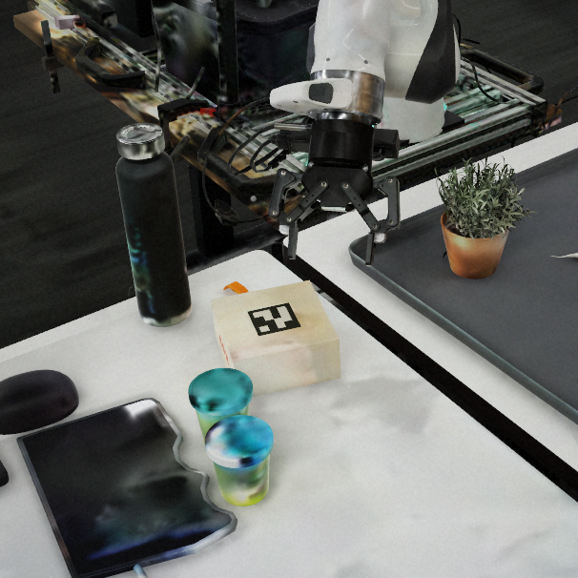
Measured from the camera, the beige box at (273, 336) is 1.32 meters away.
Looking at the surface at (253, 505) and the black flask at (154, 231), the one further back is the black flask at (154, 231).
When the potted plant at (480, 239) and the surface at (505, 517) are compared by camera distance, the farther is the potted plant at (480, 239).
